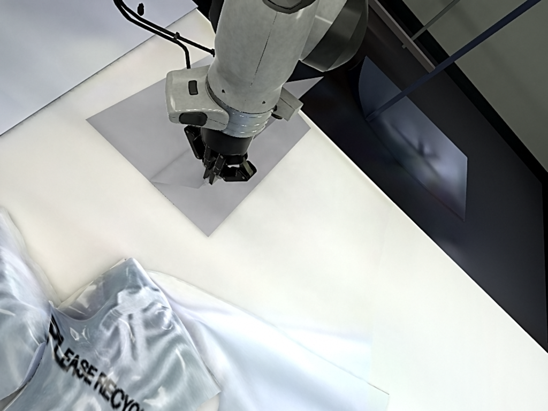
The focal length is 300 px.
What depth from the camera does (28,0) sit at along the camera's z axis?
61.9 cm

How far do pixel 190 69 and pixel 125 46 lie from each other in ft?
1.494

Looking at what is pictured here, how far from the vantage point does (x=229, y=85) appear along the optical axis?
1.052 feet

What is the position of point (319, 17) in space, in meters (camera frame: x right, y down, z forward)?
(0.050, -0.206, 0.335)

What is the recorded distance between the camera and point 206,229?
0.658 metres

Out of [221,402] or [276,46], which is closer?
[276,46]

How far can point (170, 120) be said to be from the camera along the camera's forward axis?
0.352 m

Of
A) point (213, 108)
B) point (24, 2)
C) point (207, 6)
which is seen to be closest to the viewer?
point (213, 108)

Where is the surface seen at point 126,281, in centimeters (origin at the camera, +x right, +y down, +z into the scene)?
(-24.4, 12.6, 50.2)

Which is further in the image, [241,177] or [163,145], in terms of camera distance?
[163,145]

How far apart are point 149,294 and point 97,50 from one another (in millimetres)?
536

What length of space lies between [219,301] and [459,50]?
196.9cm

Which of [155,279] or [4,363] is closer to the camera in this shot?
[4,363]

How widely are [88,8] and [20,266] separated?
0.575 m

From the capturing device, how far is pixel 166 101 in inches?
13.72

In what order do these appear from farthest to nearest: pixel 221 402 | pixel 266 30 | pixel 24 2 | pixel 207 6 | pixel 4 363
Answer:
pixel 207 6
pixel 24 2
pixel 221 402
pixel 4 363
pixel 266 30

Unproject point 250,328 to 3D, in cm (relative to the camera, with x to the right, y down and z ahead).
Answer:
(-4.9, 25.4, 63.1)

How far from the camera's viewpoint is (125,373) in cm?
43.5

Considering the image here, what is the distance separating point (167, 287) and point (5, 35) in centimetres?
56.9

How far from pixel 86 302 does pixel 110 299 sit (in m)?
0.054

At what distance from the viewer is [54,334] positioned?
43.3 centimetres

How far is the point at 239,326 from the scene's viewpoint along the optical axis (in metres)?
0.619

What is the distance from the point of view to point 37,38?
60.5 cm
